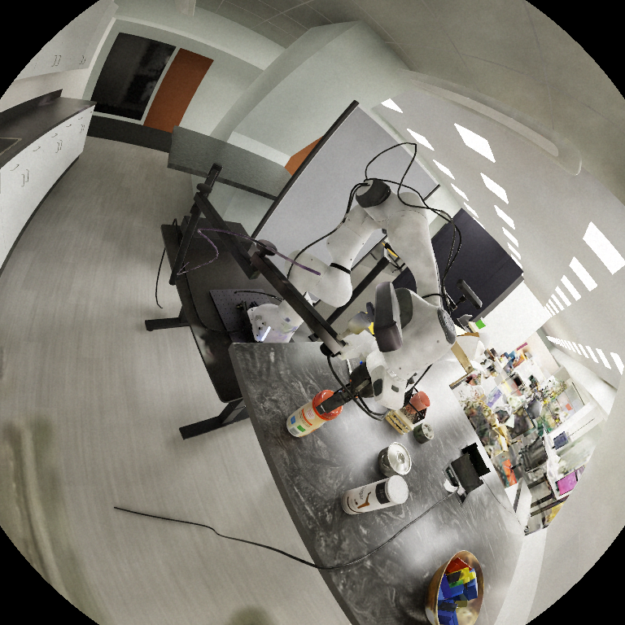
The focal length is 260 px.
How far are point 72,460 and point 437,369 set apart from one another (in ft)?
7.274

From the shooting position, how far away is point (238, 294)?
46.23 inches

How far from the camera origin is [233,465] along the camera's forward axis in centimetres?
135.2

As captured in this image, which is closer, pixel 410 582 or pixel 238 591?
pixel 410 582

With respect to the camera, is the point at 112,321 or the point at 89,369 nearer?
the point at 89,369

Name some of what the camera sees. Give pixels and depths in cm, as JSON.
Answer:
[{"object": "creamer jar", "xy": [305, 421], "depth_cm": 62.2}, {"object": "cable", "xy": [458, 490], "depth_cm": 80.1}, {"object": "white canister", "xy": [375, 495], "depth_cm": 51.2}]

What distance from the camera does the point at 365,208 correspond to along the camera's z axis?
71.7cm

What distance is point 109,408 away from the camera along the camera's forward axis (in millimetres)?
1109

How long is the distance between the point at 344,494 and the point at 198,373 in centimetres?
136.8

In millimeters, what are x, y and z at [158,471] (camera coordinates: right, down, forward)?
(-841, 868, 1062)

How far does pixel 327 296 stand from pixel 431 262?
368 millimetres

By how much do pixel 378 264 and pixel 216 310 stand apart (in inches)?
27.65

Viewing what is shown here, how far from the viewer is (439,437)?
104.8cm

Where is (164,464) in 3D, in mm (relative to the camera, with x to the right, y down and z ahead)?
(-820, 843, 1114)

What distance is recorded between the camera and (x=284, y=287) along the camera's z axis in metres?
0.415

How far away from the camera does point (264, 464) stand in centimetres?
147.3

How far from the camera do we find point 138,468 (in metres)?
1.005

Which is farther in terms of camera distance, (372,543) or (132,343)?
(132,343)
